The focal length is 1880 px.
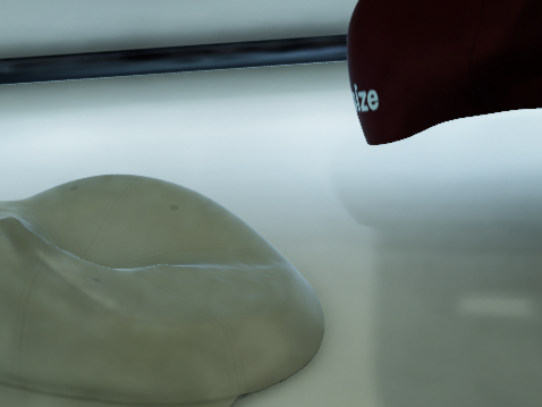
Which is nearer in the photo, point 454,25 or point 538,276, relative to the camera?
point 454,25

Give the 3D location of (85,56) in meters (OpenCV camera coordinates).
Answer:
(-0.115, -0.091, 1.160)

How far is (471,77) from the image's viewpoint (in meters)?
0.85

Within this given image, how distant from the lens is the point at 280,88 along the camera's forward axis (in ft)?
4.00

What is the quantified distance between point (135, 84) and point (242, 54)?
0.11 metres

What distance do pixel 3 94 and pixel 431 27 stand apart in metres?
0.44

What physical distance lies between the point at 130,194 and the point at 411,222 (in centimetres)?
16.1

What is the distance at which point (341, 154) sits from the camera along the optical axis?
3.659ft

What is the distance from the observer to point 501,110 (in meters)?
0.86

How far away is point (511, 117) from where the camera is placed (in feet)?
3.77

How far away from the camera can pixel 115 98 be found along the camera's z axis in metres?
1.22

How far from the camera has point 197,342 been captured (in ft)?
2.78

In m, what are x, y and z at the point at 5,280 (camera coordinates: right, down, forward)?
(-0.122, 0.035, 0.861)

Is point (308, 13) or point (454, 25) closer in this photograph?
point (454, 25)

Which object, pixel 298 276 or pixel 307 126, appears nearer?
pixel 298 276

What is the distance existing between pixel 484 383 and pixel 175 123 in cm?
37.5

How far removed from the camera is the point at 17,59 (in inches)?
45.74
